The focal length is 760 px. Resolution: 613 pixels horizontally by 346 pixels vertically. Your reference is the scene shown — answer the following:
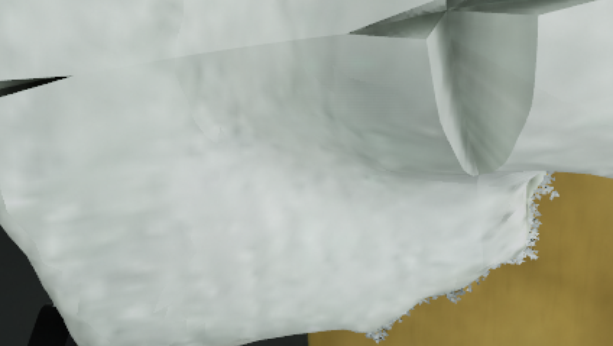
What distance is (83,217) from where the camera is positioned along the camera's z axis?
0.292ft

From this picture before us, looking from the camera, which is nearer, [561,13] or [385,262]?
[561,13]

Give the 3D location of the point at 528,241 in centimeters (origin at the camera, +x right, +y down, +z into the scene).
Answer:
(3.3, 1.0, 11.3)

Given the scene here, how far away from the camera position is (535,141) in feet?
0.26

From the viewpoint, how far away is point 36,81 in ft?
0.30

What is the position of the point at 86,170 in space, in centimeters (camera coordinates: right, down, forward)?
(-2.5, 0.0, 8.7)

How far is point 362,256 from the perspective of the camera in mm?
106

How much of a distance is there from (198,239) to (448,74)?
38 mm

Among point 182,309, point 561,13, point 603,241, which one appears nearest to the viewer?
point 561,13

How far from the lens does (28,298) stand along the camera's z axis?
1.18 meters

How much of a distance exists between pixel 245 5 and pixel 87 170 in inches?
1.01

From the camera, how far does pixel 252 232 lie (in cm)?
10.2

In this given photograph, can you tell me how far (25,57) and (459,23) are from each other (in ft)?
0.18

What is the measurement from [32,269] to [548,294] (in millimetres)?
1021

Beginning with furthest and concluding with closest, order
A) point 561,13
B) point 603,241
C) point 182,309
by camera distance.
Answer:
point 603,241 → point 182,309 → point 561,13

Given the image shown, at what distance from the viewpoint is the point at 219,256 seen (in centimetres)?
10.1

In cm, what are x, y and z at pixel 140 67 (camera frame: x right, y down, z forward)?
(-1.9, -1.2, 8.7)

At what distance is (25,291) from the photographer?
1.17 meters

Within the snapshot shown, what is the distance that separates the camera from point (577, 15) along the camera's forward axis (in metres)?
0.07

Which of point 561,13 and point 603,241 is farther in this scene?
point 603,241

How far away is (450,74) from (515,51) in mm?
19
